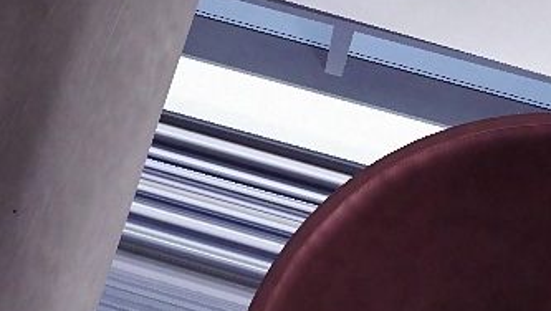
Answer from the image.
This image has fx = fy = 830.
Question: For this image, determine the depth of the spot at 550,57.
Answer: ~147.3 cm.

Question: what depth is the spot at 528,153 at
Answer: ~19.2 cm.

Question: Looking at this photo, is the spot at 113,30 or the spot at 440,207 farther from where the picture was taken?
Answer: The spot at 113,30.

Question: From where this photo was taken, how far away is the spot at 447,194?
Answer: ~20.0 cm.

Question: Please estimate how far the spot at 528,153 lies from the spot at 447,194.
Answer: ~2.1 cm.

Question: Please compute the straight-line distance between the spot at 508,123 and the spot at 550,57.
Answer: ~137.1 cm.

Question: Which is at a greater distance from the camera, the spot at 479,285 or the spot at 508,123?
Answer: The spot at 479,285.

